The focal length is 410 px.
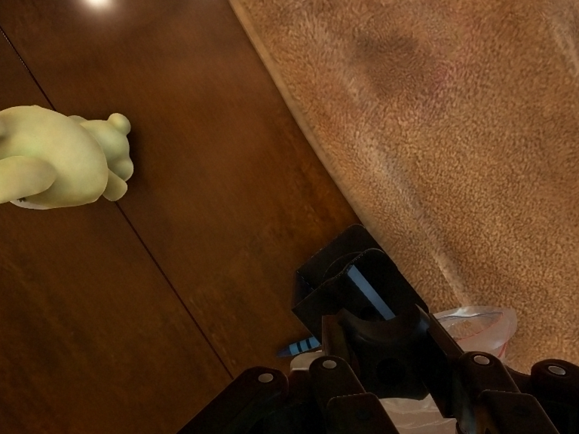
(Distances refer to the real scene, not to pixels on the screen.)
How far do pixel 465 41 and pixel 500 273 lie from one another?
162 millimetres

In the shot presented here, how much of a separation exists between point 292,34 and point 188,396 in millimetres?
271

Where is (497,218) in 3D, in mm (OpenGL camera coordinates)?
(147, -1, -283)

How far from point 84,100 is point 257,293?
17.9 cm

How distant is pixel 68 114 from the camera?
0.285 metres

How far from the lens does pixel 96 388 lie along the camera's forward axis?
31.3cm

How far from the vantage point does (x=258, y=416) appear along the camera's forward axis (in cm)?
10.2

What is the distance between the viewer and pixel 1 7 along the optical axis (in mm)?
276

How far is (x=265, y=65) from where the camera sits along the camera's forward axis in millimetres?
277

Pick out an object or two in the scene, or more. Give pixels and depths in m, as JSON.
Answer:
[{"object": "black clamp", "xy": [363, 289], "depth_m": 0.194}, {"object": "blue crayon", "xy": [308, 343], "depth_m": 0.298}, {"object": "cream rabbit toy", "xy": [50, 169], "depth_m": 0.194}]

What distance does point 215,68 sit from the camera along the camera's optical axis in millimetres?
280

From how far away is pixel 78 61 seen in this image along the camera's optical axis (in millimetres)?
280

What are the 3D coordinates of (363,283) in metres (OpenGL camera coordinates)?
(0.035, -0.032, -0.195)

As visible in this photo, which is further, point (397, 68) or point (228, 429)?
point (397, 68)

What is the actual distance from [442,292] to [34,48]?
324 millimetres

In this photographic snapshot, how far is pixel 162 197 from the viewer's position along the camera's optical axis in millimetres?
292

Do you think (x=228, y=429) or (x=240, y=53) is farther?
(x=240, y=53)
